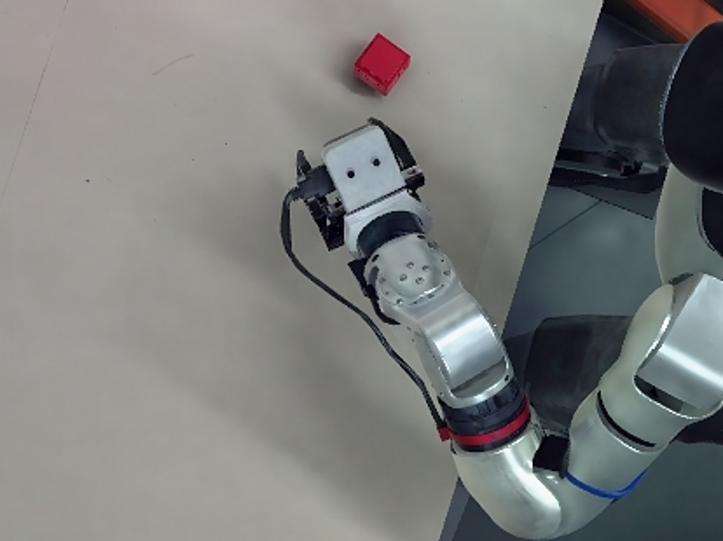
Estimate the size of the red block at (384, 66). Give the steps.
Real size ~ 3.5 cm
Edge pixels: (363, 51), (399, 77)
Size in the image = sqrt((399 - 363)**2 + (77 - 51)**2) = 44 px
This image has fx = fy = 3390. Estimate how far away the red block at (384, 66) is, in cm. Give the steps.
Distance from the camera = focal length * real size / size in the image = 3390 * 3.5 / 44 = 269.7 cm
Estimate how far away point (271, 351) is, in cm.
262.5
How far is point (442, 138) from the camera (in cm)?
265.7
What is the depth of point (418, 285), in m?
2.454
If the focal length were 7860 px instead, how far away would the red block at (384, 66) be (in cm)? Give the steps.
Distance from the camera = focal length * real size / size in the image = 7860 * 3.5 / 44 = 625.2 cm
